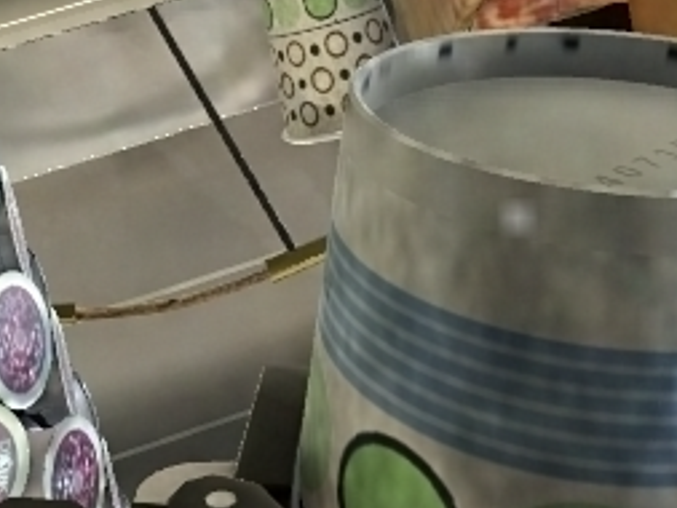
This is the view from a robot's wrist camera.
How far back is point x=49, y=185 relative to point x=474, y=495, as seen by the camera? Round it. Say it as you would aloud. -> fifty-five centimetres
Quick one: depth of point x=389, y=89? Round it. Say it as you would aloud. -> thirteen centimetres
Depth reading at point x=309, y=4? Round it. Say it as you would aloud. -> fifty-seven centimetres
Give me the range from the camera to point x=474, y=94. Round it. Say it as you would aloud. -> fourteen centimetres
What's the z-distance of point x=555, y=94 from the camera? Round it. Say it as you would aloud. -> fourteen centimetres
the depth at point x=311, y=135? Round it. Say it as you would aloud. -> fifty-nine centimetres
